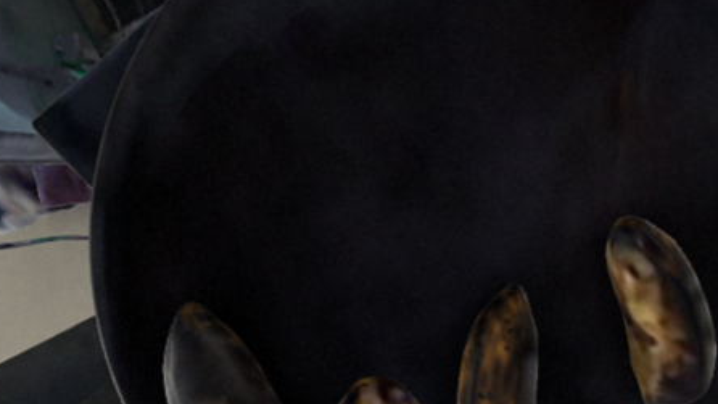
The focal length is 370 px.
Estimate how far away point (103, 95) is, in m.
0.160
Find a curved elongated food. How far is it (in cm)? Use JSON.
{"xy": [635, 251], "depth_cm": 12.8}
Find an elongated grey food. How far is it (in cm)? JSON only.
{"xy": [210, 396], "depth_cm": 12.8}
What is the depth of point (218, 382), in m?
0.130
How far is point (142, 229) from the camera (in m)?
0.140
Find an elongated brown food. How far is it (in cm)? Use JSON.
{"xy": [504, 375], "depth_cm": 12.7}
